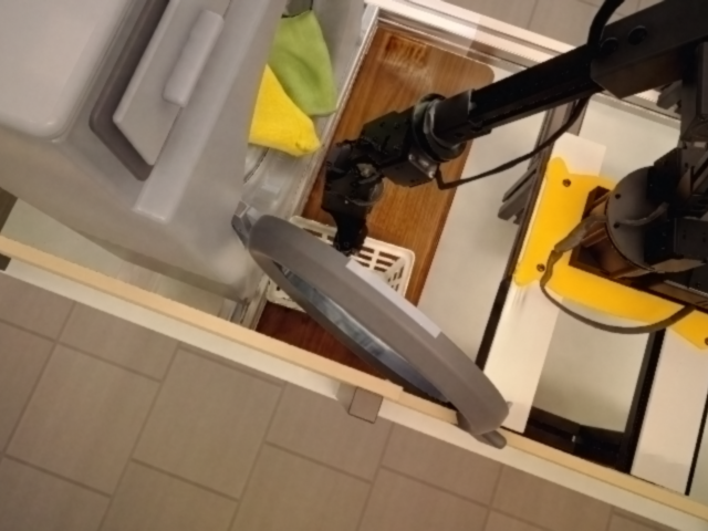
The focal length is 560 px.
Which one is closer to the lens, the washing machine door at (408, 357) or the white basket at (408, 259), in this image?
[a] the washing machine door [b] the white basket
[a]
What's the as-the-crow-flies distance from the white basket at (408, 259) to the washing machine door at (408, 357)?
[a] 177 millimetres [b] 301 millimetres [c] 868 millimetres [d] 511 millimetres
[b]
Give me the depth of the washing machine soap drawer at (152, 83).
[a] 91 millimetres [b] 56 millimetres [c] 245 millimetres [d] 150 millimetres
[c]
How far is pixel (282, 394) from where the picture was taken?
[a] 1490 millimetres [b] 416 millimetres [c] 787 millimetres [d] 2819 millimetres
[a]
How much distance separates the camera from pixel (178, 466)?
[a] 1440 millimetres [b] 2743 millimetres
[a]
Report the depth value at pixel (187, 362).
[a] 3251 millimetres [b] 315 millimetres [c] 1493 millimetres [d] 685 millimetres
[c]
Depth comparison between pixel (138, 194) and pixel (320, 273): which is farther?
[a] pixel (138, 194) [b] pixel (320, 273)
[b]
Say which is nearer to the lens: pixel (40, 69) or pixel (189, 208).
[a] pixel (189, 208) [b] pixel (40, 69)
[b]
